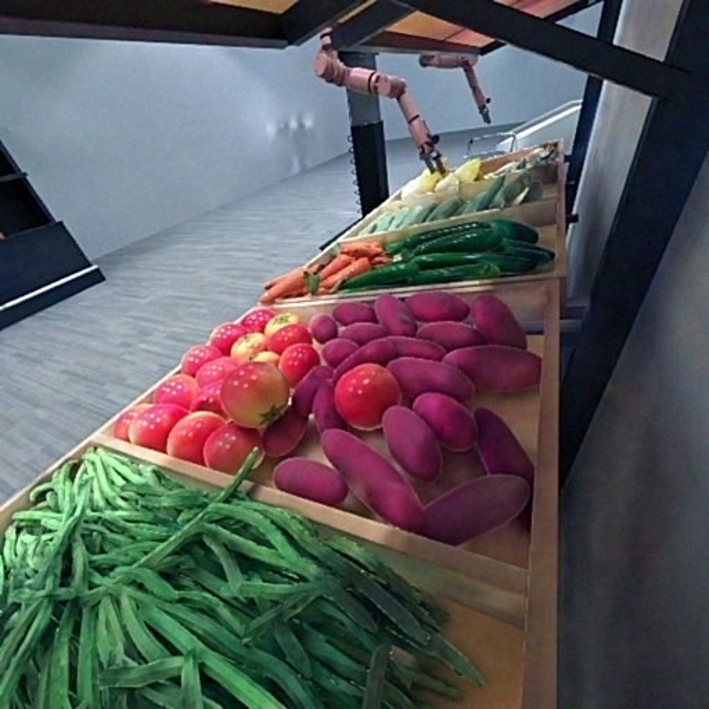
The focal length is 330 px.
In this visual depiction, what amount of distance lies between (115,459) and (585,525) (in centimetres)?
69.8

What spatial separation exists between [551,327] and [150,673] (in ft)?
1.438

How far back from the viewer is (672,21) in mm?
524

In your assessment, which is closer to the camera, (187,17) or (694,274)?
(187,17)

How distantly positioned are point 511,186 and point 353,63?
1.274 metres

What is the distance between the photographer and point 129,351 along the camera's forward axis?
2.023 m

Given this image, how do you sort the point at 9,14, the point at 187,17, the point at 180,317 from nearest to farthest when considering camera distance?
the point at 9,14 → the point at 187,17 → the point at 180,317

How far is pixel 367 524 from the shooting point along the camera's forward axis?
249 mm

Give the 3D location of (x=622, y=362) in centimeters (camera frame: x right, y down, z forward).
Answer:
(38.9, 1.1, 47.4)

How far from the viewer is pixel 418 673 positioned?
0.210 meters

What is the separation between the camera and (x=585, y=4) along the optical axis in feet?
3.240

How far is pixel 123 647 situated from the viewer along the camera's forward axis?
8.50 inches

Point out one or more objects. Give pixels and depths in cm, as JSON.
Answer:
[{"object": "cabbage", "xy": [468, 175], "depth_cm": 111.4}, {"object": "sweet potato", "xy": [439, 407], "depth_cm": 32.9}, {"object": "cucumber", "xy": [431, 262], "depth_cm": 64.2}, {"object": "green beans", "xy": [168, 554], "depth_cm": 26.2}, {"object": "tomato", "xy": [357, 393], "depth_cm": 35.9}]

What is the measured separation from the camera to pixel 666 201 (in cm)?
32.3

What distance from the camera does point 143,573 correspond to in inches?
9.78

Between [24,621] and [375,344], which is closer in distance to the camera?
[24,621]

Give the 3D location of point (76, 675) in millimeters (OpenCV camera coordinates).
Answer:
(-186, 215, 219)

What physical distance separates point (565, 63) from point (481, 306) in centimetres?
25.0
